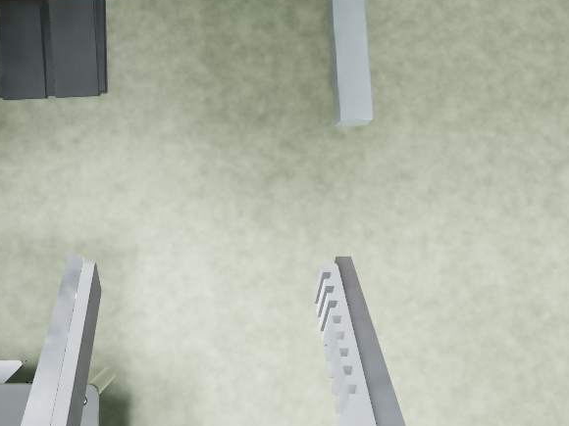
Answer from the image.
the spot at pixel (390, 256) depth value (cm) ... 104.4
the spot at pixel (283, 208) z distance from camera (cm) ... 102.6
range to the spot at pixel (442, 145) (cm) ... 108.1
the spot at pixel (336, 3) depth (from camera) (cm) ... 101.0
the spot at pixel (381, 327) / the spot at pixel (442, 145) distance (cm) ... 35.9
